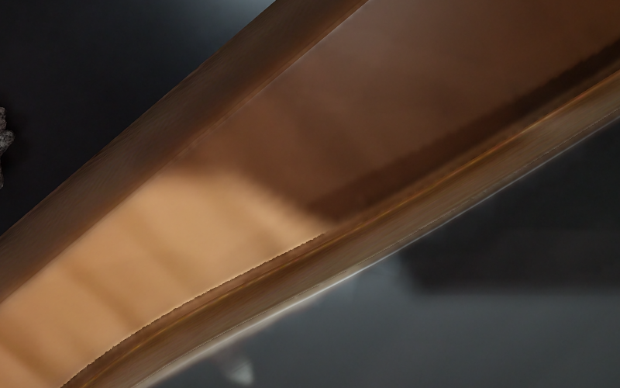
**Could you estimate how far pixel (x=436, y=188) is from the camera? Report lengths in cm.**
14 cm

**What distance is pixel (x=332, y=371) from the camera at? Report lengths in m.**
0.14 m

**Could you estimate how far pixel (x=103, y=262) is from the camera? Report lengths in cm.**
14 cm

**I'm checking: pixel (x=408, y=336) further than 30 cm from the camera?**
No

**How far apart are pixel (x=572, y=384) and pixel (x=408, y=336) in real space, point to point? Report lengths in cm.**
3 cm

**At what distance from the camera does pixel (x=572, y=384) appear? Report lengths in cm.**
15 cm

